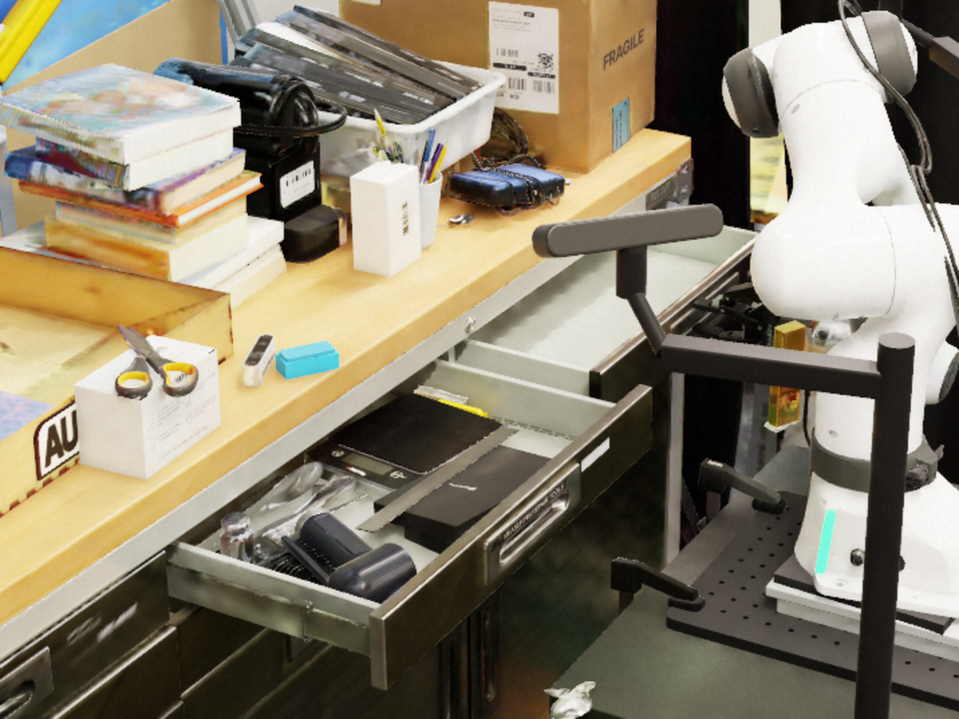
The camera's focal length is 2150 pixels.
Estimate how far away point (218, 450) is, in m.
2.26
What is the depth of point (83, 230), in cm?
255.1
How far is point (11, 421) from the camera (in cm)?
226.2
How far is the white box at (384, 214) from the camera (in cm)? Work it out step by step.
Real size ≈ 14.6 cm
Edges: (383, 160), (387, 276)
Apparent size = √((387 - 383)² + (276 - 160)²) = 116 px
Distance from the camera = focal length · real size / apparent size = 2150 · 14.6 / 116 = 270.6 cm
